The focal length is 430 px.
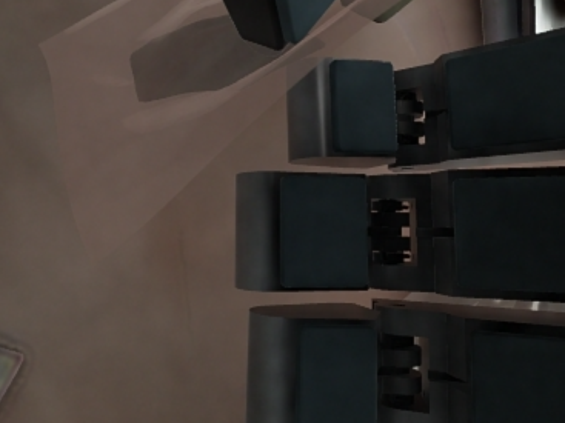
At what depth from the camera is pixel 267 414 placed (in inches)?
3.28

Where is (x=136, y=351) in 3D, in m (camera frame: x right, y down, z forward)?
(-0.081, 0.075, 0.226)

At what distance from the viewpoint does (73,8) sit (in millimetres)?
170

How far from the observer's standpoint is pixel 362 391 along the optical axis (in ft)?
0.28

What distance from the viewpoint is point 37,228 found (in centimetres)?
18.8

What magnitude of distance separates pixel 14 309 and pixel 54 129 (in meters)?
0.09

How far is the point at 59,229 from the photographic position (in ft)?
0.63

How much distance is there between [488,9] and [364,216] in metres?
0.22

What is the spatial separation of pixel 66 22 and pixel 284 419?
0.18 meters

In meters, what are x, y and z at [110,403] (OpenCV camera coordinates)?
(-0.096, 0.104, 0.228)

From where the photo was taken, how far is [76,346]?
0.693 feet

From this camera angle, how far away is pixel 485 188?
0.298 ft

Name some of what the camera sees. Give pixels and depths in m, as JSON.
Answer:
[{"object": "filled zip lock bag", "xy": [162, 100], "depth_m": 0.101}]

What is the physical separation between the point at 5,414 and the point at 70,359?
0.04m

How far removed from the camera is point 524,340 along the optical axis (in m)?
0.09

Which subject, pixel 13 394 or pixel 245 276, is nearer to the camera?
pixel 245 276
